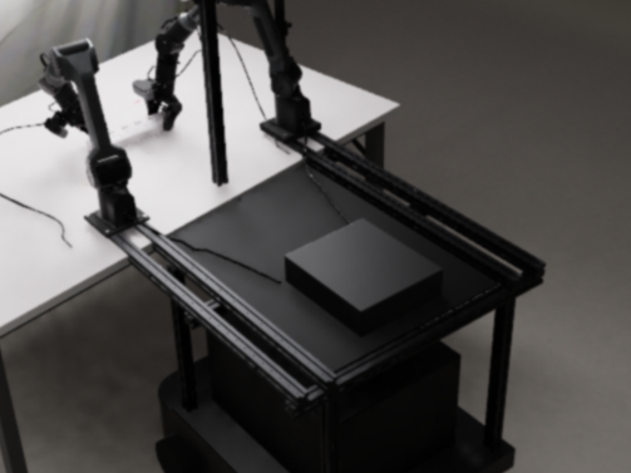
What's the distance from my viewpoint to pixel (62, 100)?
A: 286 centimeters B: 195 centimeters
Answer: A: 286 centimeters
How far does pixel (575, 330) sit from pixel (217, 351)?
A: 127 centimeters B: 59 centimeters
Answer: A: 127 centimeters
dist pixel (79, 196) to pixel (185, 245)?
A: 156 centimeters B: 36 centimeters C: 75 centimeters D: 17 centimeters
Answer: B: 36 centimeters
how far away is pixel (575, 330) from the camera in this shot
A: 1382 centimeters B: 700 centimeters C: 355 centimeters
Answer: C: 355 centimeters
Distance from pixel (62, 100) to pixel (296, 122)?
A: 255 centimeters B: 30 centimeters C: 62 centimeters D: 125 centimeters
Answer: C: 62 centimeters
